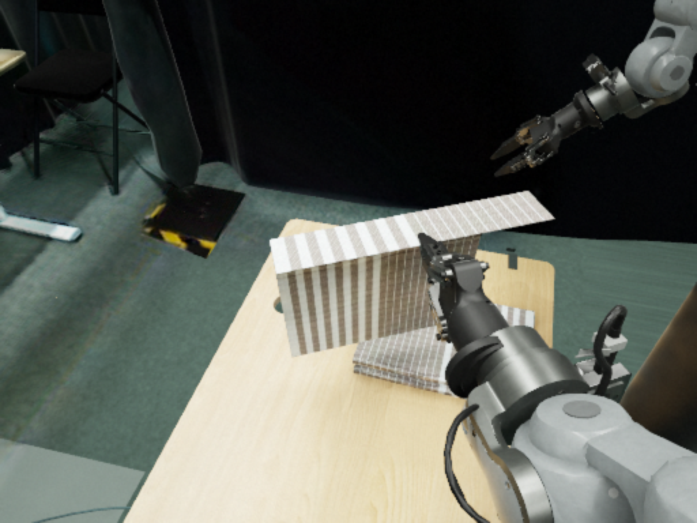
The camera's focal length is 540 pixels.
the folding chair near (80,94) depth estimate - 2.09 m
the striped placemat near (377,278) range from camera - 0.80 m
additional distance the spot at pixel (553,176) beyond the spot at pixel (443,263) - 1.41 m
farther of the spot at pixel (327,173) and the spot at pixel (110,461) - the spot at pixel (327,173)
